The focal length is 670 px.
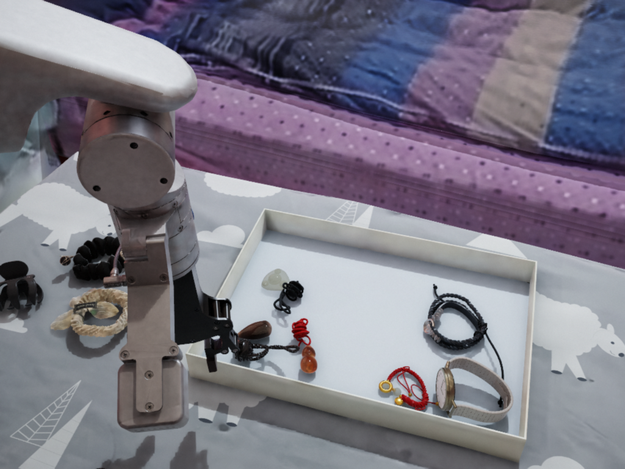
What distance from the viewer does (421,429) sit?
2.062 ft

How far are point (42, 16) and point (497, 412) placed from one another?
1.652 ft

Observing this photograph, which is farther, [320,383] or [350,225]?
[350,225]

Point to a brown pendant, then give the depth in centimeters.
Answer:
(257,328), 71.1 centimeters

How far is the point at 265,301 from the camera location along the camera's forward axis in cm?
76.0

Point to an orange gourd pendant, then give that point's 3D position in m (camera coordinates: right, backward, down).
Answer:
(296, 331), at (-0.017, -0.708, 0.103)

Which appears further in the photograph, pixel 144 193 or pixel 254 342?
pixel 254 342

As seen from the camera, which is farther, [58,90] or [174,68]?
[174,68]

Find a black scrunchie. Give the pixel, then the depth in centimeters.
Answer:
[88,270], 78.0 centimeters

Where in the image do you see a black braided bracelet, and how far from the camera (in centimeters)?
[458,345], 70.6 centimeters

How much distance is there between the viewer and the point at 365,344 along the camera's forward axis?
713 millimetres

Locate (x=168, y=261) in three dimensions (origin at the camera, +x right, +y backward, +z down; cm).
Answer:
(-9.8, -45.0, 1.8)

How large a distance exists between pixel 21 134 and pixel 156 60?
0.296 feet

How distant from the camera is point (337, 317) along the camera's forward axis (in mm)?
742

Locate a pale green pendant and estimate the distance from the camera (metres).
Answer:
(275, 276), 0.771 metres

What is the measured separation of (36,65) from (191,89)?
0.09m

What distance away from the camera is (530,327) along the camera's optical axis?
704 mm

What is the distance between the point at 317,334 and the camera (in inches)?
28.50

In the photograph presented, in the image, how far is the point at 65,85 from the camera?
36.5 centimetres

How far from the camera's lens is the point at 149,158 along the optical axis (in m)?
0.40

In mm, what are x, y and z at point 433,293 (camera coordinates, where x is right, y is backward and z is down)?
(140, -770, 68)

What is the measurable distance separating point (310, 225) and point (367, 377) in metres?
0.22
